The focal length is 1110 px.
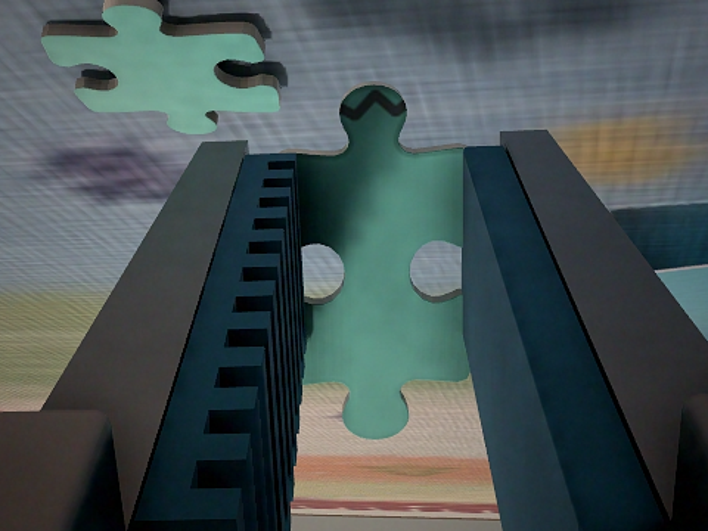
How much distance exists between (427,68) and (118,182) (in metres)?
0.051

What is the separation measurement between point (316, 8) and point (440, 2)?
1.1 cm

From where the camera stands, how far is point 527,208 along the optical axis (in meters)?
0.071

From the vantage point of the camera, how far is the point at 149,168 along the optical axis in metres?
0.138

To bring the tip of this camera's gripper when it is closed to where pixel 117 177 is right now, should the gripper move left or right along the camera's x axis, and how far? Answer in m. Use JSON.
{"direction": "left", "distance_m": 0.032}

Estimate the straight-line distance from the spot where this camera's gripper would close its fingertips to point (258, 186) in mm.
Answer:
15

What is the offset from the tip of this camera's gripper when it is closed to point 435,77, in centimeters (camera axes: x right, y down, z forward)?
(0.6, -1.7, 2.4)

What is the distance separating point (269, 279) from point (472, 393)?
221 millimetres

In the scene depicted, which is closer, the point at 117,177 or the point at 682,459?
the point at 682,459

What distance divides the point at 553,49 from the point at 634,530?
7.2cm

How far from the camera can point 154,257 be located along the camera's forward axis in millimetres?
64

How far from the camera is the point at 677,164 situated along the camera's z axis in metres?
0.132

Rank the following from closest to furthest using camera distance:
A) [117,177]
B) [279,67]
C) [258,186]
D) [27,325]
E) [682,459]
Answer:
[682,459]
[258,186]
[279,67]
[117,177]
[27,325]

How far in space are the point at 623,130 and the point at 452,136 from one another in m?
0.019

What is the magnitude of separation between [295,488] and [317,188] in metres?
0.480

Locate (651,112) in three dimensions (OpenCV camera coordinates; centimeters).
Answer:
(3.1, -1.6, 11.8)

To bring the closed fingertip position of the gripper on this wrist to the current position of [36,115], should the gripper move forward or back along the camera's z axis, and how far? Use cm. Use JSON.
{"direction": "forward", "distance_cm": 3.6}

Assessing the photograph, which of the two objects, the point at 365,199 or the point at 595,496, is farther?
the point at 365,199

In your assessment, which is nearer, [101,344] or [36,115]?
[101,344]

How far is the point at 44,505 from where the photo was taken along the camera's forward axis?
32 millimetres

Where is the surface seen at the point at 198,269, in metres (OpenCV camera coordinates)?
(-0.009, 0.000, 0.062)

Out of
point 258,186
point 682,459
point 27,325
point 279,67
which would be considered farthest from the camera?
point 27,325

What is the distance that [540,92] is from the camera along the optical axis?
0.374ft

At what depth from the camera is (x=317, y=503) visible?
632 mm

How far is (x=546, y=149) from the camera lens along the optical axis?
80mm

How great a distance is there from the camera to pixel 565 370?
5.1 cm

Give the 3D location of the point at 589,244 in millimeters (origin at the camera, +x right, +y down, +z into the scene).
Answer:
(13, -1, 63)
